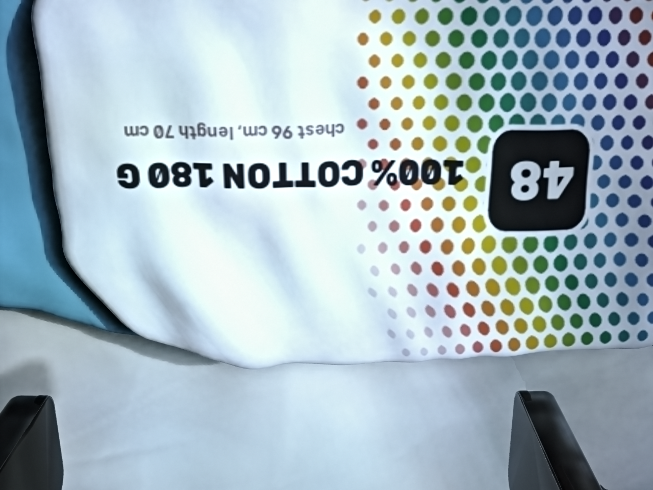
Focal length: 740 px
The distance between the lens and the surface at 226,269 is 279 mm.
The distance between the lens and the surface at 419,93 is 259 mm.
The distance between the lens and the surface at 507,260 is 278 mm.
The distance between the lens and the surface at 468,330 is 288 mm.
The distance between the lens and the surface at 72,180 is 266 mm.
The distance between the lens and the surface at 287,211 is 267 mm.
